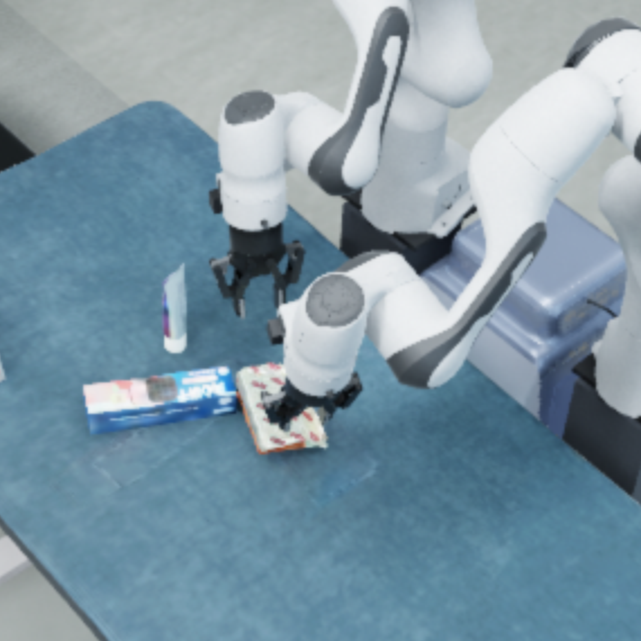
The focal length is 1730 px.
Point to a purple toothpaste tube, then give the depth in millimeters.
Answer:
(176, 293), 2524 millimeters

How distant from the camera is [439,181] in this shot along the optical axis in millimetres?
2749

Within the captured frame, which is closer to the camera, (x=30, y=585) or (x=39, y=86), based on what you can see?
(x=30, y=585)

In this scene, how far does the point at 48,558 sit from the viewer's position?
2.349 m

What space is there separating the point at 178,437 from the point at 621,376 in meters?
0.645

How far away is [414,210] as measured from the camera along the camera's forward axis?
2762 millimetres

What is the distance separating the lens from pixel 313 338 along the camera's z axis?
206.8cm

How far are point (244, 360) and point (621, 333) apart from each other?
1.819 feet

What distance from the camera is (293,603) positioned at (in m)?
2.320

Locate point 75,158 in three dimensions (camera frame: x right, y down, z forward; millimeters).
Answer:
(-412, -272, 2888)

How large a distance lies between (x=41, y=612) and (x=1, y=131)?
930mm

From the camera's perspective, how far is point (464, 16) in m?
2.502

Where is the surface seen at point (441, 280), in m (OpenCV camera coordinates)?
(0.195, -0.065, 2.799)

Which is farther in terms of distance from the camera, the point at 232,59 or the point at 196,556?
the point at 232,59

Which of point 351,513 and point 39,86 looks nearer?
point 351,513

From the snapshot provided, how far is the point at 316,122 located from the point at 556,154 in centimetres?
41.4

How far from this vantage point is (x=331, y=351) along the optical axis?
2081 millimetres

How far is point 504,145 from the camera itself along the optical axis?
2.021 metres
